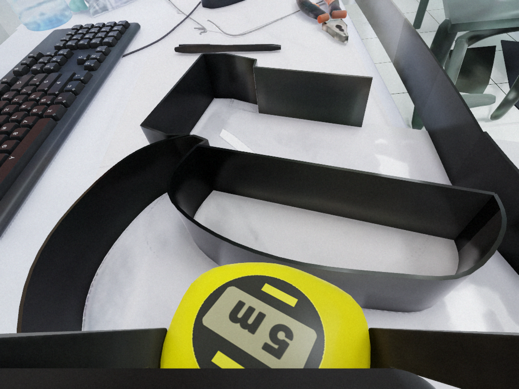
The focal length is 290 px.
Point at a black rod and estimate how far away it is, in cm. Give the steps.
Position in the image: (273, 46)
Opposite edges: (214, 48), (281, 47)
Size in the image = √((281 - 214)² + (48 - 47)²) = 67 px
Actual size ≈ 8.7 cm
Depth = focal length × actual size / size in the image = 290 × 8.7 / 67 = 37.7 cm
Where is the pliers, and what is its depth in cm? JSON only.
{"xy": [307, 7], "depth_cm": 40.9}
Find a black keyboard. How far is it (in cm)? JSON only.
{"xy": [26, 125], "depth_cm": 29.3}
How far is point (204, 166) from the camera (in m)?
0.212
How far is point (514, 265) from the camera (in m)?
0.173
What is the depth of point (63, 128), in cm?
29.6
